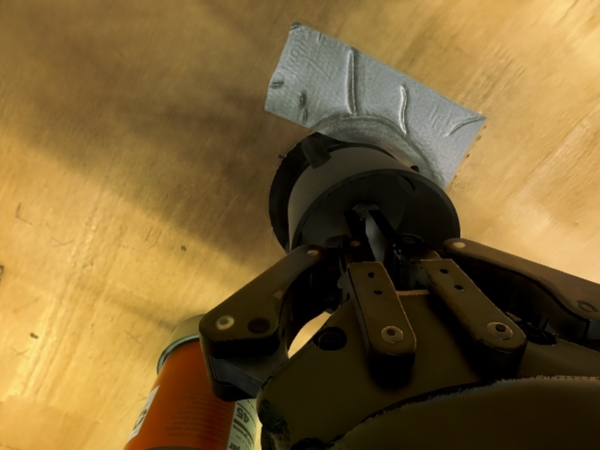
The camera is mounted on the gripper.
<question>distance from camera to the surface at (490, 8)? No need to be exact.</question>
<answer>approx. 16 centimetres</answer>
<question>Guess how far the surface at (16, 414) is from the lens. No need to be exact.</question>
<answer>approx. 27 centimetres</answer>
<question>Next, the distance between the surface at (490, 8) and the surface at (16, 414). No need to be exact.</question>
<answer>approx. 46 centimetres</answer>
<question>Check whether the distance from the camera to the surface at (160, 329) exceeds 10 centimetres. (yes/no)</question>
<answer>yes</answer>
